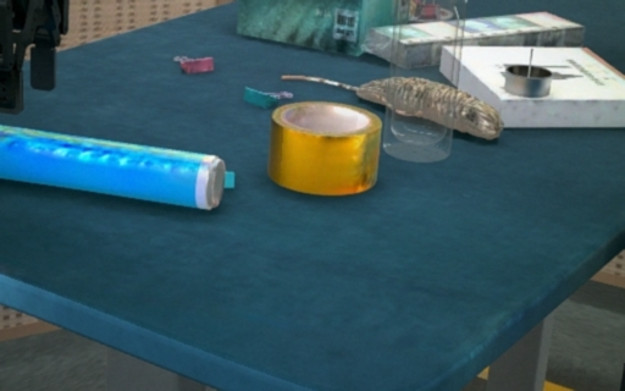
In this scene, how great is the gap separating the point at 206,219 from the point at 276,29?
59.2cm

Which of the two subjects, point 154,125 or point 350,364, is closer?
point 350,364

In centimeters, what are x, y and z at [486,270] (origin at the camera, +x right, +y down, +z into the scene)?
(13.9, 6.0, 116.2)

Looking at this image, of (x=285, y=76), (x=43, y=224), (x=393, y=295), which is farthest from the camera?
(x=285, y=76)

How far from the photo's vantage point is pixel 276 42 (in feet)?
5.806

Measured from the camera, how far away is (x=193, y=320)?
104.1 cm

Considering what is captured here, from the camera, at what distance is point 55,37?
4.155 feet

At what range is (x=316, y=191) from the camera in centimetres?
129.2

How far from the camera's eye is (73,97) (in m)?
1.509

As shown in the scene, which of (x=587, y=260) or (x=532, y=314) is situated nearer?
(x=532, y=314)

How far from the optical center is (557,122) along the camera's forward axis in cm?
152.4

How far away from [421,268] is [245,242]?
0.144m

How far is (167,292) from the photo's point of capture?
1.082 meters

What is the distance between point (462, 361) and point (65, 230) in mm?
355

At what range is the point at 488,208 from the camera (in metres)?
1.293

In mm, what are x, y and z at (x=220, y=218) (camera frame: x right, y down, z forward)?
(-78, 19, 1226)

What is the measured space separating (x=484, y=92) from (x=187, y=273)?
21.40 inches

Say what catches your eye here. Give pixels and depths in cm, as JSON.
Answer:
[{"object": "clear tumbler", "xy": [413, 77], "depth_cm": 136.3}, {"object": "blue plastic wrapped roll", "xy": [73, 169], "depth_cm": 123.8}, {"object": "tape roll", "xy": [330, 165], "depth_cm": 128.3}, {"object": "small silver round container", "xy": [538, 84], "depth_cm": 150.9}, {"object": "teal binder clip", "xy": [260, 98], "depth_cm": 152.1}, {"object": "pink binder clip", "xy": [203, 65], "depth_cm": 162.5}]
